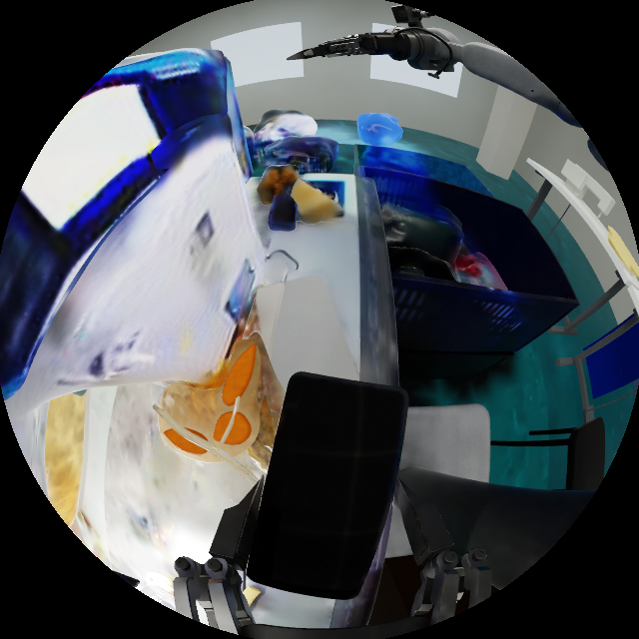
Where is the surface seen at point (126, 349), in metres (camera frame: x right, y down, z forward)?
(-0.087, 0.014, 0.074)

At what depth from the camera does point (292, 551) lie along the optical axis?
78 millimetres

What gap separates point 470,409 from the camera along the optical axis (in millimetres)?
541

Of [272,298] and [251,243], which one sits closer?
[251,243]

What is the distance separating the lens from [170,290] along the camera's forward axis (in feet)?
0.340

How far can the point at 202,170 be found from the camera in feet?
0.317

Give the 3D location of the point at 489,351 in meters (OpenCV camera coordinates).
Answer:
(0.561, 0.107, 0.587)

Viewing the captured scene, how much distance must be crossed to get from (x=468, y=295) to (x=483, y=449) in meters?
0.514

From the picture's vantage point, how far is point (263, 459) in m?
0.144

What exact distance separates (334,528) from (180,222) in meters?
0.189

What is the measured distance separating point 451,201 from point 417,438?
726 millimetres

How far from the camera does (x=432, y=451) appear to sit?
49.5 centimetres

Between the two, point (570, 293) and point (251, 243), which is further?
point (570, 293)

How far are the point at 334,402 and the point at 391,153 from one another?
1.158 metres

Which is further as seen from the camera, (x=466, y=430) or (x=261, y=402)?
(x=466, y=430)

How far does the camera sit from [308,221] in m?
0.272

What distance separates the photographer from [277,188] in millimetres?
294

